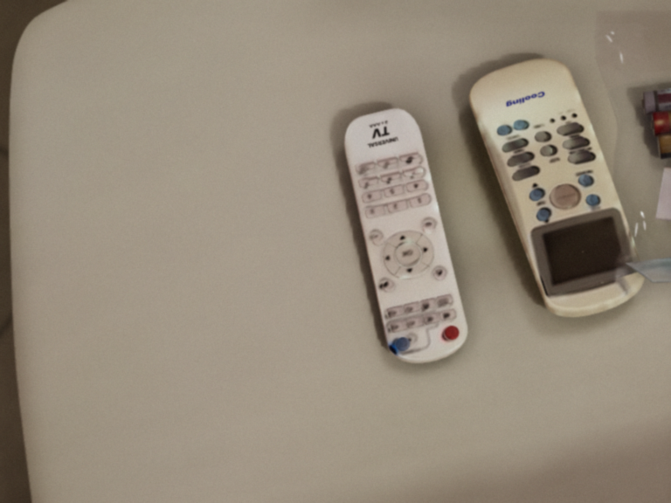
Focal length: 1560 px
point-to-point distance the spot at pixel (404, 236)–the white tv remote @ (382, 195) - 29 mm
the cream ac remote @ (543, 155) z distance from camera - 865 mm
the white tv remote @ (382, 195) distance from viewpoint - 884 mm
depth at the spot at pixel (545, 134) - 870 mm
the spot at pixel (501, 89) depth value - 894 mm
